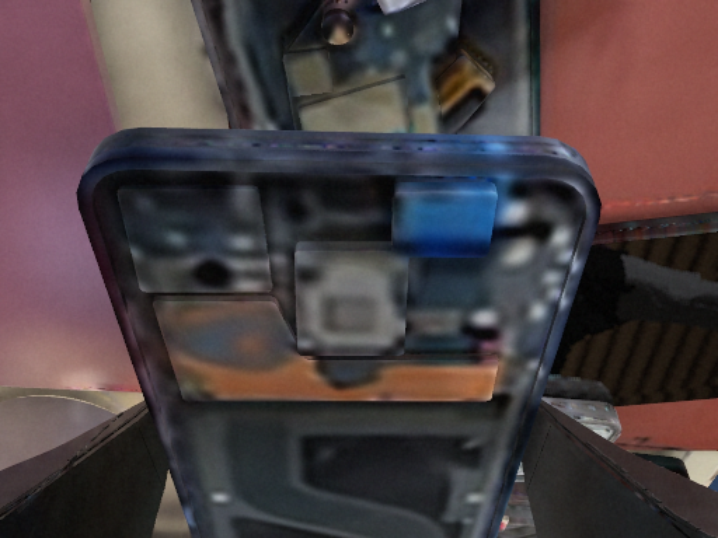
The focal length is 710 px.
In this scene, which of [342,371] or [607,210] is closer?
[342,371]

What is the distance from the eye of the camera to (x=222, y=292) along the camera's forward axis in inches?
4.43

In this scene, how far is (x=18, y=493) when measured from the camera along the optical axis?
90 mm

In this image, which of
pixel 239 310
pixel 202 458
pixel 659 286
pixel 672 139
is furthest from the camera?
pixel 659 286

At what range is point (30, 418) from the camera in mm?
267

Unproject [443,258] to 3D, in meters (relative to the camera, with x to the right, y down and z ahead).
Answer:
(0.013, -0.002, 0.109)

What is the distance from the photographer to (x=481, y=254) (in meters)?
0.105

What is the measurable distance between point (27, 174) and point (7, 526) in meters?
0.132

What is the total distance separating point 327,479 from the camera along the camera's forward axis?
0.155 m

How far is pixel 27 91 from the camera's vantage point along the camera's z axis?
6.96 inches

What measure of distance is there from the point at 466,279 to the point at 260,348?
0.037 metres

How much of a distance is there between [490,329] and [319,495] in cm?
6.4

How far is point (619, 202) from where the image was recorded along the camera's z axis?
0.212 meters

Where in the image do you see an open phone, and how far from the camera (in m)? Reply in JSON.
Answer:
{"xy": [456, 276], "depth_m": 0.111}

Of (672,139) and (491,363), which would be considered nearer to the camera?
(491,363)

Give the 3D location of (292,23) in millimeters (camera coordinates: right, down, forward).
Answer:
(-15, -57, 164)

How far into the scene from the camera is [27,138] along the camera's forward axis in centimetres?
18.6

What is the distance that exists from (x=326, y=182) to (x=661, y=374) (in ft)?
0.633
